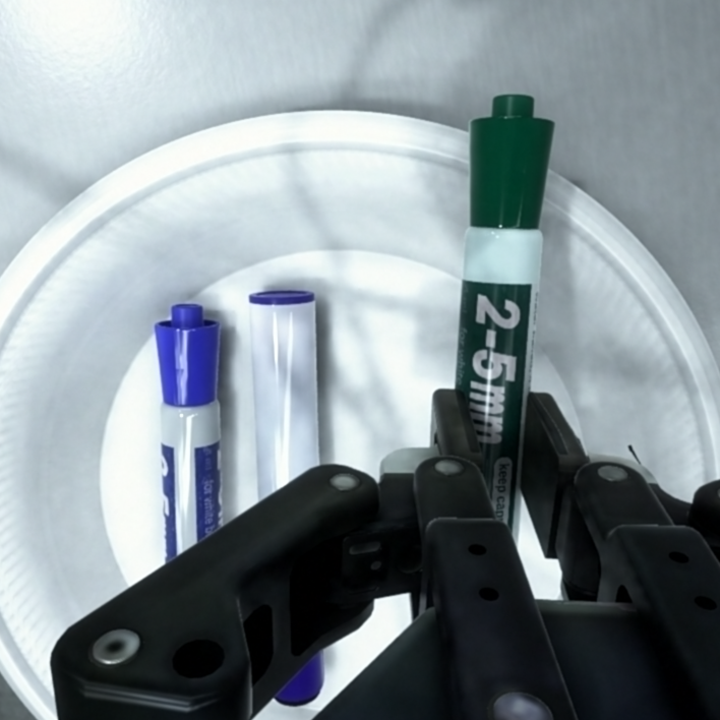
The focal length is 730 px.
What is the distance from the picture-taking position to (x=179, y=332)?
20.3cm

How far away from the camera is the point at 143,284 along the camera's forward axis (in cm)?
20.7

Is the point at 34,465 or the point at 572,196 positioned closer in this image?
the point at 572,196

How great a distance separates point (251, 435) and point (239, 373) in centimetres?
2.0

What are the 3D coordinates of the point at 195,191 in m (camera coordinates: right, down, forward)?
(-0.043, -0.044, 0.189)

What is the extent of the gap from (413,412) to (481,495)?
0.345 feet

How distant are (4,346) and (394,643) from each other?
152 millimetres

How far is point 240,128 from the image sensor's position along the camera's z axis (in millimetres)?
182

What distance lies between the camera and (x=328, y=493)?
0.390ft

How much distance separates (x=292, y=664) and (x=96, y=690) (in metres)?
0.040

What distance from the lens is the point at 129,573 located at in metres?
0.238

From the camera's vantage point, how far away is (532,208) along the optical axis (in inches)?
6.18

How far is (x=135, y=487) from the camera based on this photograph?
232 millimetres

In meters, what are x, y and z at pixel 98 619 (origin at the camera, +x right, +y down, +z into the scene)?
(-0.032, 0.032, 0.089)

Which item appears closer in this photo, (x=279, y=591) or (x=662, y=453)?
(x=279, y=591)

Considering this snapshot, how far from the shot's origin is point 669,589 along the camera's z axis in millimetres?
92

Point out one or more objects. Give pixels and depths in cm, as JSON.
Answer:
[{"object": "blue marker", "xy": [197, 476], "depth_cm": 21.3}, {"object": "thick white marker", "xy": [291, 328], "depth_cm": 20.2}]

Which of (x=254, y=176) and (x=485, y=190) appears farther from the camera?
(x=254, y=176)
